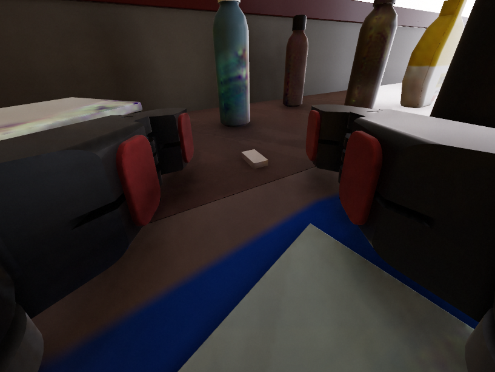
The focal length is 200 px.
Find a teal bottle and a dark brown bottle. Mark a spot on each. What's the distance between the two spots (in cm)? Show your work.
Teal bottle: pixel (225, 23), depth ≈ 23.2 cm
Dark brown bottle: pixel (377, 51), depth ≈ 31.8 cm
Offset across the image ≈ 23.6 cm
Depth offset = 31.8 - 23.2 = 8.6 cm
Straight-line distance = √(offset across the image² + depth offset²) = √(23.6² + 8.6²) = 25.1 cm
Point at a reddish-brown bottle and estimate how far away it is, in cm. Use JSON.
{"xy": [294, 96], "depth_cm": 39.4}
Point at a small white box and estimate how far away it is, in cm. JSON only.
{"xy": [257, 158], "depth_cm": 18.9}
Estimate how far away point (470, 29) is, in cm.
9.1
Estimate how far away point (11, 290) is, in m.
0.044
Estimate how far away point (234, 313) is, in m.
0.075
